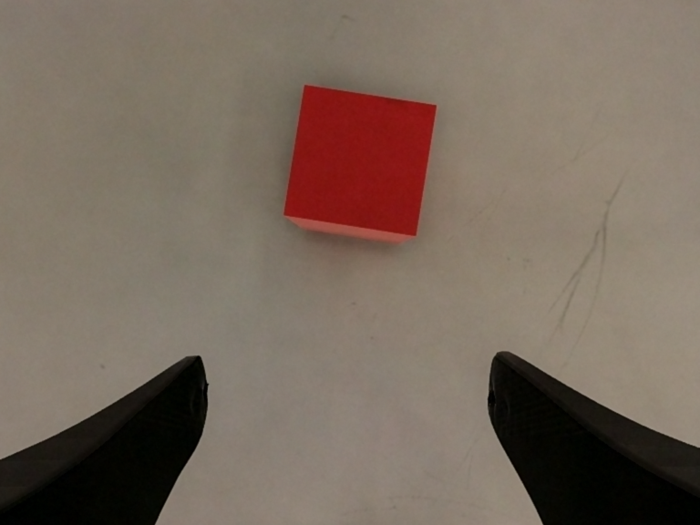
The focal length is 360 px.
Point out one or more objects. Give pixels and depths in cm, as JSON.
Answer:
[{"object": "red cube", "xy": [361, 197], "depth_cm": 13.5}]

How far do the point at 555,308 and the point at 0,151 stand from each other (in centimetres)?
29.6

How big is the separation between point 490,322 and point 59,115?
0.245m

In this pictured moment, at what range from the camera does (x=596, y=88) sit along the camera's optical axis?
0.604 ft

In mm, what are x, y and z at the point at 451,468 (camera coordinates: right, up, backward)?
(52, -105, -184)

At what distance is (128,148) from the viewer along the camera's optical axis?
187 millimetres

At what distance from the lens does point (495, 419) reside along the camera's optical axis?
111 mm

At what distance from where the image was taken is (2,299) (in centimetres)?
18.7

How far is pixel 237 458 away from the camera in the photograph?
0.185m

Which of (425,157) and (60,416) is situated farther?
(60,416)

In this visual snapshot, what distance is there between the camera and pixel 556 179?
184mm

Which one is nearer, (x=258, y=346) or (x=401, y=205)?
(x=401, y=205)

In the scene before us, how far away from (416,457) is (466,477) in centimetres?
2.7

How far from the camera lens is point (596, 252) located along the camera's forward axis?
0.184 m

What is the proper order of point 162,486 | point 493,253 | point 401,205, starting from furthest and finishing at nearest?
point 493,253
point 401,205
point 162,486

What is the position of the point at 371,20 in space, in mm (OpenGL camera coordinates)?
(11, 124, -186)

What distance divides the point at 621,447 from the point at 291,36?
8.16 inches

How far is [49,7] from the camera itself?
18.7 cm
